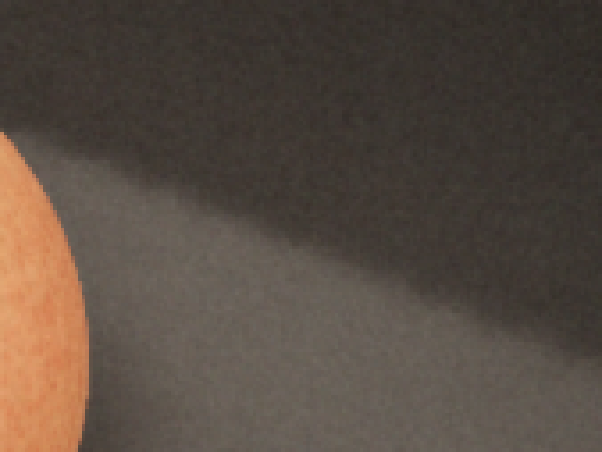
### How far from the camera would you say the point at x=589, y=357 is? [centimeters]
27.0 centimeters.

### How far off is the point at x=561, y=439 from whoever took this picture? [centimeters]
26.6 centimeters.

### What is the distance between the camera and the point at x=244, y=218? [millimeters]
271 millimeters.

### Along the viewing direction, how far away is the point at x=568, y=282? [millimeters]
272 millimeters.

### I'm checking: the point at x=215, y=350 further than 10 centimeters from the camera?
Yes.

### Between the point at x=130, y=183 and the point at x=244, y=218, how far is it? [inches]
0.6 inches.

